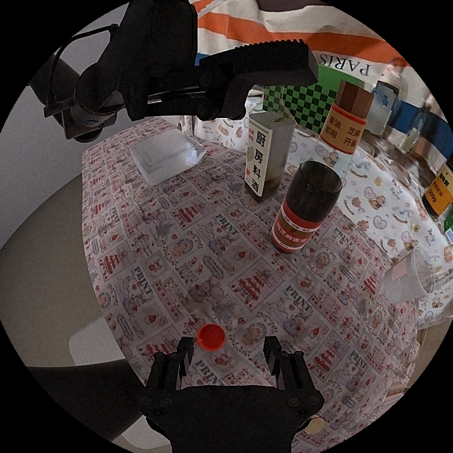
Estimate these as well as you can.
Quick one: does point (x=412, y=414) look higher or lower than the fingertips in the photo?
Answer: lower
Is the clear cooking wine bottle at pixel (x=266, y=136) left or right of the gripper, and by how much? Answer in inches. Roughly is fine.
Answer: 2 inches right
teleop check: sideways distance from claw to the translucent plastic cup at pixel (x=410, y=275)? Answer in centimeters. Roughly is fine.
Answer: 33 centimeters right
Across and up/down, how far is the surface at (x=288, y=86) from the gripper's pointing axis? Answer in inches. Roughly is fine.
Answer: 4 inches right; 14 inches up
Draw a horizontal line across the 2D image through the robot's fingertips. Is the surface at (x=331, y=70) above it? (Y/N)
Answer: Y
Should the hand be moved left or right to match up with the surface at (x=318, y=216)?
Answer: right
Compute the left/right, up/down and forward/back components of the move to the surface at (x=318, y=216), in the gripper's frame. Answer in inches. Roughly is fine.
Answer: 4 inches right; 4 inches up; 3 inches forward
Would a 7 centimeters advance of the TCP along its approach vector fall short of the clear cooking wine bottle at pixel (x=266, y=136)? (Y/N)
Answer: Y
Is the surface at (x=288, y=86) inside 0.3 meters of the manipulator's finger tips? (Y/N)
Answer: N
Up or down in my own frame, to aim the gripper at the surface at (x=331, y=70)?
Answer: up
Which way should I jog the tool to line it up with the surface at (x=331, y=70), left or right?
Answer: right
